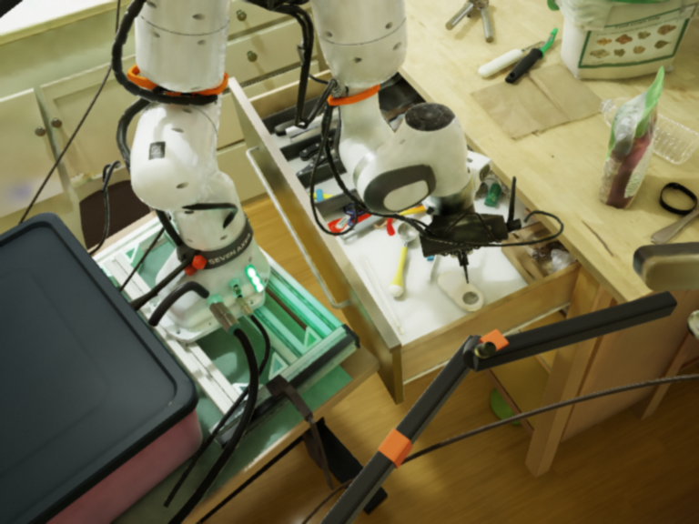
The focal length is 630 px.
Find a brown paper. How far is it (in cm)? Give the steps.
Position in the image: (531, 111)
Edges: (489, 116), (586, 84)
Apparent span = √((586 − 489)² + (116 − 84)²) = 102 px
Actual span ≈ 21.0 cm
Distance = focal length × actual span / apparent span = 630 × 21.0 / 102 = 129.7 cm
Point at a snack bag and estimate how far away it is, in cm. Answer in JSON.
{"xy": [626, 135], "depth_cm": 92.5}
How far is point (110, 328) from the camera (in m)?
0.94
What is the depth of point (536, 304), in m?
1.10
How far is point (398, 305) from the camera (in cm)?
117.5
